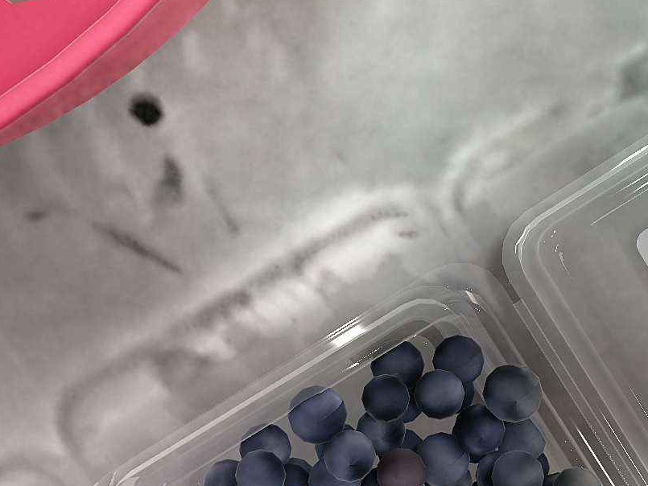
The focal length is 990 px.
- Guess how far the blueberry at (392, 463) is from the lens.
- 251 mm
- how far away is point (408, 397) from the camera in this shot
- 249 mm
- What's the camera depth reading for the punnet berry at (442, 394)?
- 246 mm
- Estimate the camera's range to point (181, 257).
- 275 mm
